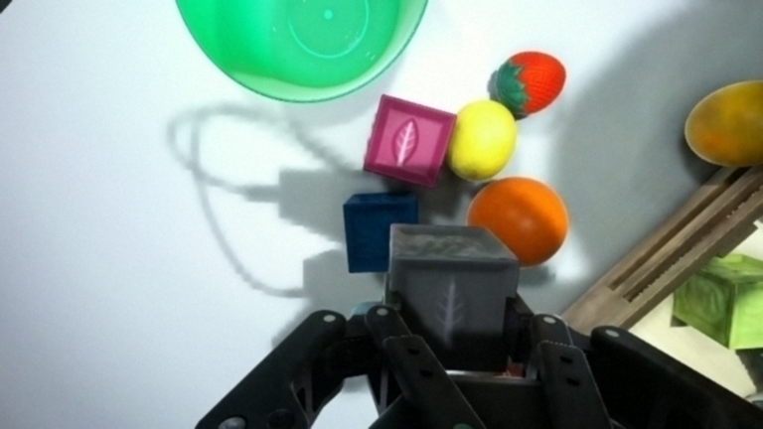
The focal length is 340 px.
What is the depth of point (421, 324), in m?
0.150
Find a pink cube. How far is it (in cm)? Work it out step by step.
Location: (418, 139)
Opposite edges: (398, 179), (419, 104)
Size in pixels = √((419 - 398)² + (179 - 104)²) = 78 px
True size ≈ 5.3 cm
Depth = focal length × true size / size in pixels = 340 × 5.3 / 78 = 23.1 cm
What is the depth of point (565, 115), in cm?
27.6
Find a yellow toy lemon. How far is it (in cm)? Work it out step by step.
Location: (479, 157)
Opposite edges: (472, 180), (493, 101)
Size in pixels = √((493 - 472)² + (180 - 101)²) = 82 px
True size ≈ 5.8 cm
Depth = focal length × true size / size in pixels = 340 × 5.8 / 82 = 24.0 cm
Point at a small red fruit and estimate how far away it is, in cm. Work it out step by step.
Location: (532, 89)
Opposite edges: (507, 59), (551, 103)
Size in pixels = √((551 - 507)² + (103 - 59)²) = 62 px
True size ≈ 4.6 cm
Depth = focal length × true size / size in pixels = 340 × 4.6 / 62 = 25.2 cm
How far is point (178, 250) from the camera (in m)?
0.318
